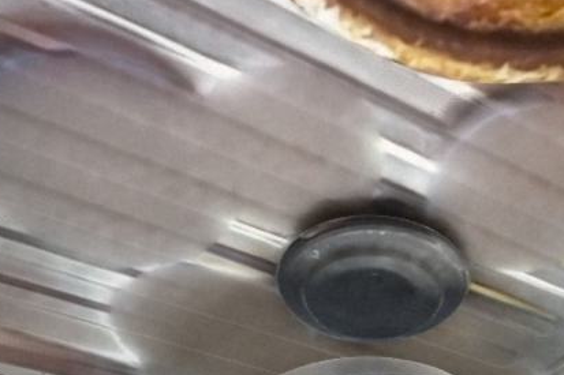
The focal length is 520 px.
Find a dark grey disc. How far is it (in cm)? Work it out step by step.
Location: (418, 263)
Edge pixels: (277, 279), (468, 279)
Size in the image = 468 - 277 = 191 px
Physical size ≈ 8.7 cm
Distance = focal length * physical size / size in the image = 520 * 8.7 / 191 = 23.7 cm
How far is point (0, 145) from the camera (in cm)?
20.4
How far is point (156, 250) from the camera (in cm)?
23.9
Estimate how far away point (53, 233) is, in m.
0.235
